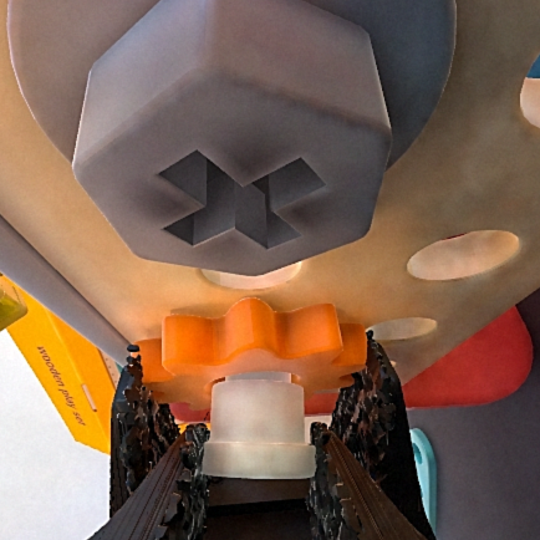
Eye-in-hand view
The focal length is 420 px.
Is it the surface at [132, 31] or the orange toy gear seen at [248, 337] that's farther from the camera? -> the orange toy gear seen at [248, 337]
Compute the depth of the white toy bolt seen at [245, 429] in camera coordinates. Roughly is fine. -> 3 inches
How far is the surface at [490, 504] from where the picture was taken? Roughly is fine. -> 9 inches
